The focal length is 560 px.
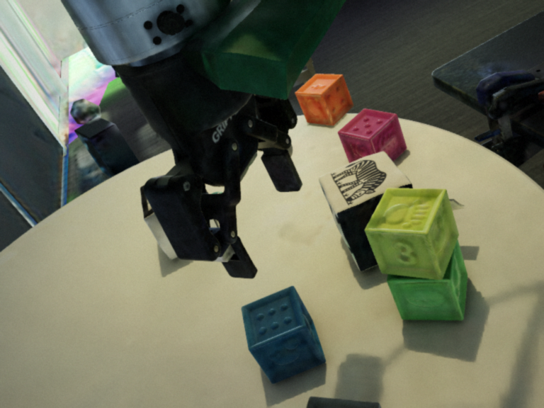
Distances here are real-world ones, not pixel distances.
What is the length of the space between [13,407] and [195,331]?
0.227 meters

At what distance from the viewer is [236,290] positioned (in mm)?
638

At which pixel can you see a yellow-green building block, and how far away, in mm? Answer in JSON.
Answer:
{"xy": [398, 231], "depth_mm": 448}

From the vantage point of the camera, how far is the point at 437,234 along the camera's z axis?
0.461 m

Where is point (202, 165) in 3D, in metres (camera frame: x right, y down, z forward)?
(-0.043, -0.024, 0.346)

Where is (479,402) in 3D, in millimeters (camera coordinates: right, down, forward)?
(159, 152, 432)

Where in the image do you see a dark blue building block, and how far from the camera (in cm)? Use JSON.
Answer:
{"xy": [279, 314], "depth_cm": 51.2}

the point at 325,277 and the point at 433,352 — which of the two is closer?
the point at 433,352

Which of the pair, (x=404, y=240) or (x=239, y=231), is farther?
(x=239, y=231)

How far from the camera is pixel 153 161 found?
38.58 inches

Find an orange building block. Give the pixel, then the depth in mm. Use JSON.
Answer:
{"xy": [325, 93], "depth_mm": 814}

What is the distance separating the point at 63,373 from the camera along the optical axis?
2.115 ft

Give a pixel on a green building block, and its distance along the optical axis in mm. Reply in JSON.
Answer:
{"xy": [438, 304], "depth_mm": 491}

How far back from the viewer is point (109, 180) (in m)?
0.988

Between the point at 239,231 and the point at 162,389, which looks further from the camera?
the point at 239,231

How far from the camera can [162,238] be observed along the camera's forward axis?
0.702 metres

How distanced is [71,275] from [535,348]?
60.6 cm

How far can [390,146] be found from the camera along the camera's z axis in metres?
0.699

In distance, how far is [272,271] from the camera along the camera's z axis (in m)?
0.639

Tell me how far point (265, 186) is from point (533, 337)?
41.3 cm

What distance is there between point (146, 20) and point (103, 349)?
465 mm
